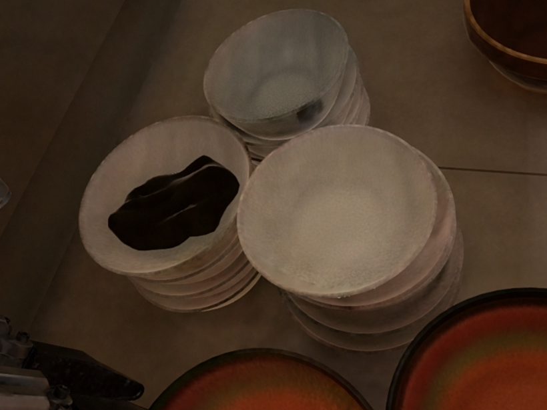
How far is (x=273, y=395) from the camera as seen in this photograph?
0.247 metres

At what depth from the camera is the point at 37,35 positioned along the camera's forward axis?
1.367 feet

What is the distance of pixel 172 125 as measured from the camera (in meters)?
0.394

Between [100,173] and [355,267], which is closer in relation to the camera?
[355,267]

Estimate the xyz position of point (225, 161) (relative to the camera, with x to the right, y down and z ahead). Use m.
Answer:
(-0.037, -0.034, 0.387)

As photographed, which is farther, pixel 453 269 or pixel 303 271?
pixel 453 269

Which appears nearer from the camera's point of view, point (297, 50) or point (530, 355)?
point (530, 355)

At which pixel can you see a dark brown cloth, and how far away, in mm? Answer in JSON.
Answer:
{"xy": [168, 207], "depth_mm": 362}

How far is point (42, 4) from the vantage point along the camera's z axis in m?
0.419

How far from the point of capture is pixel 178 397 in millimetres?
234

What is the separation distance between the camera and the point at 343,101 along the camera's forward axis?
0.412m

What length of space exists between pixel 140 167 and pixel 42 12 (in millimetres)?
156

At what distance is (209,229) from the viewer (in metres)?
0.359

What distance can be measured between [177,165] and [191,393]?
0.214 meters

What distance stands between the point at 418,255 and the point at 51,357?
21.9cm

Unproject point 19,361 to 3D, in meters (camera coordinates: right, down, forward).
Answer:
(-0.102, 0.062, 0.196)

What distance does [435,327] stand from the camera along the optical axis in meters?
0.224

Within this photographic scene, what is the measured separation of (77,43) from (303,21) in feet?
0.684
